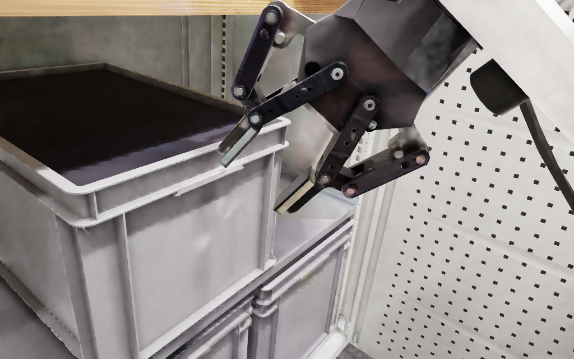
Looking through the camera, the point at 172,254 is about 59 cm away.
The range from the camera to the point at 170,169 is 53 cm.
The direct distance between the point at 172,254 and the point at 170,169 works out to 14 cm.
